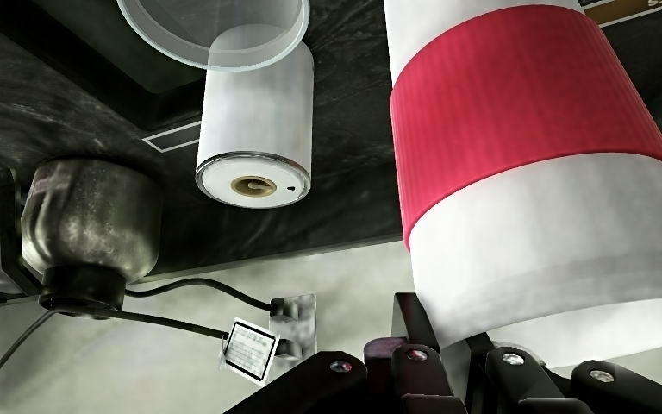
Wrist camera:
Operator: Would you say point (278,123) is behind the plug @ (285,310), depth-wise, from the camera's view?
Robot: no
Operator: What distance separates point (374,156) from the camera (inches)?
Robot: 25.0 inches
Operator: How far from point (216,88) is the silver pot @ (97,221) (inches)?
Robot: 10.8 inches
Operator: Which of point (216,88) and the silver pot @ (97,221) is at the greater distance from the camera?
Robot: the silver pot @ (97,221)
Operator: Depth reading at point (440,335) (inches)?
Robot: 5.4 inches
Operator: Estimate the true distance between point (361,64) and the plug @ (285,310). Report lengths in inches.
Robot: 11.6 inches
